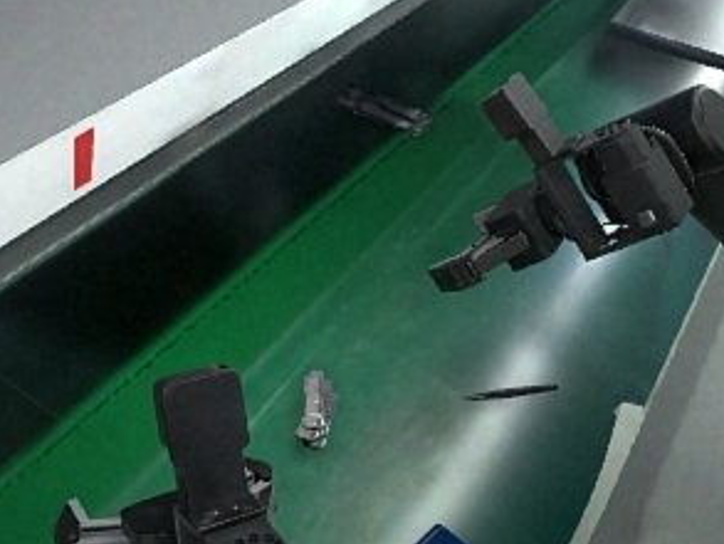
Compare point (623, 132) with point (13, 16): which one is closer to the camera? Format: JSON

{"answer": "point (13, 16)"}

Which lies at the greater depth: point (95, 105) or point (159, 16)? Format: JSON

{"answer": "point (159, 16)"}

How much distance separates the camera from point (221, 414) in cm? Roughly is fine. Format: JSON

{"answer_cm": 51}

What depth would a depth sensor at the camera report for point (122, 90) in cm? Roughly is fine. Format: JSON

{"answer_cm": 55}

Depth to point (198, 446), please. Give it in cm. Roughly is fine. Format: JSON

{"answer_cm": 50}

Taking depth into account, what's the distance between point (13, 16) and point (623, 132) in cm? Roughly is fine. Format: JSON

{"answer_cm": 48}

